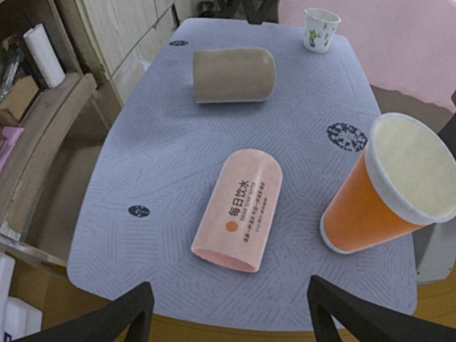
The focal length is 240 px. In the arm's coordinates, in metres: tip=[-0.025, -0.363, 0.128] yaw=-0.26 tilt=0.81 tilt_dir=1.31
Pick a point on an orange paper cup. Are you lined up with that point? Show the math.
Orange paper cup: at (421, 186)
Spot straight below the gripper: (229, 295)
Gap right in the image ≈ 0.163 m
Gap up in the image ≈ 0.065 m
Image right, in the arm's axes = (cos(yaw), sin(yaw)) = (cos(-0.26), sin(-0.26)) = (0.966, -0.257)
Image up, in the arm's axes = (-sin(yaw), cos(yaw)) = (0.257, 0.966)
Move = gap right × image right + gap up × image up = 0.163 × (0.966, -0.257) + 0.065 × (0.257, 0.966) = (0.174, 0.021) m
New position = tip + move = (-0.025, -0.363) + (0.174, 0.021) = (0.149, -0.342) m
Length of the move = √(0.174² + 0.021²) = 0.175 m
Lined up (within 0.02 m)? 0.175 ≥ 0.02, so no
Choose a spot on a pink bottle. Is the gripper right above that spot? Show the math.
Pink bottle: at (224, 235)
Spot straight below the gripper: (229, 295)
Gap right in the image ≈ -0.004 m
Gap up in the image ≈ 0.045 m
Image right, in the arm's axes = (cos(yaw), sin(yaw)) = (cos(-0.26), sin(-0.26)) = (0.966, -0.257)
Image up, in the arm's axes = (-sin(yaw), cos(yaw)) = (0.257, 0.966)
Move = gap right × image right + gap up × image up = -0.004 × (0.966, -0.257) + 0.045 × (0.257, 0.966) = (0.008, 0.044) m
New position = tip + move = (-0.025, -0.363) + (0.008, 0.044) = (-0.017, -0.319) m
Length of the move = √(0.008² + 0.044²) = 0.045 m
Lined up (within 0.02 m)? 0.045 ≥ 0.02, so no
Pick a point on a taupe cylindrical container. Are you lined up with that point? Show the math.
Taupe cylindrical container: at (231, 78)
Spot straight below the gripper: (229, 295)
Gap right in the image ≈ 0.002 m
Gap up in the image ≈ 0.237 m
Image right, in the arm's axes = (cos(yaw), sin(yaw)) = (cos(-0.26), sin(-0.26)) = (0.966, -0.257)
Image up, in the arm's axes = (-sin(yaw), cos(yaw)) = (0.257, 0.966)
Move = gap right × image right + gap up × image up = 0.002 × (0.966, -0.257) + 0.237 × (0.257, 0.966) = (0.063, 0.228) m
New position = tip + move = (-0.025, -0.363) + (0.063, 0.228) = (0.038, -0.135) m
Length of the move = √(0.063² + 0.228²) = 0.237 m
Lined up (within 0.02 m)? 0.237 ≥ 0.02, so no
